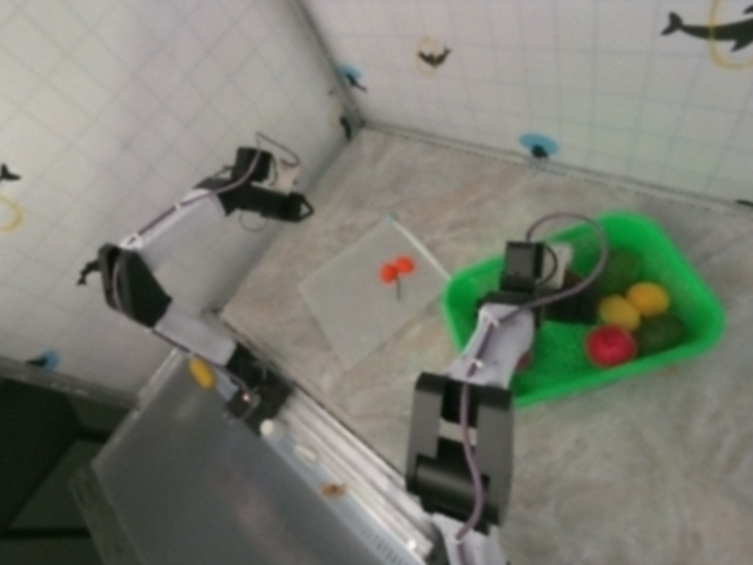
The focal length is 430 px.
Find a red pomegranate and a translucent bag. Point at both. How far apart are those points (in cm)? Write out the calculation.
Red pomegranate: at (608, 354), depth ~ 67.2 cm
Translucent bag: at (372, 305), depth ~ 97.6 cm
Gap in the image plane ~ 36.0 cm
Depth gap = 97.6 - 67.2 = 30.4 cm
Straight-line distance = sqrt(gap in the image plane**2 + depth gap**2) = sqrt(36.0**2 + 30.4**2) = 47.1 cm
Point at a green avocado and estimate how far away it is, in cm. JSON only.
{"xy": [670, 328], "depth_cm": 65.9}
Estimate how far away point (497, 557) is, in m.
0.503
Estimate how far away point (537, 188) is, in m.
0.944
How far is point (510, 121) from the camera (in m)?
0.958
